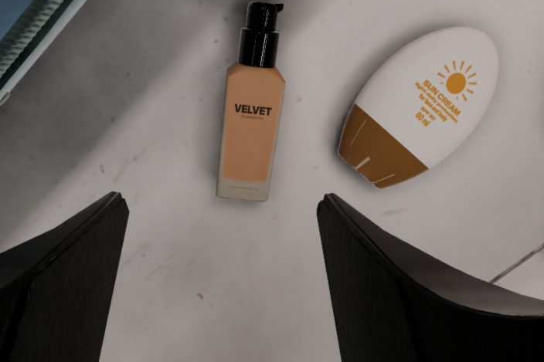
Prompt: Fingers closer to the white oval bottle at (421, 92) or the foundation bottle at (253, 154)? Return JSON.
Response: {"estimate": "foundation bottle"}

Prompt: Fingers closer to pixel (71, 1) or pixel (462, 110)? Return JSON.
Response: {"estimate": "pixel (71, 1)"}

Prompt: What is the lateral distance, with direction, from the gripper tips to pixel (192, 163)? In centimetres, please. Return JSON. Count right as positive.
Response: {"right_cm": -2.2}

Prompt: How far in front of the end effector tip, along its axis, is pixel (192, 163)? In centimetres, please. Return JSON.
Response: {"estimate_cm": 8.3}

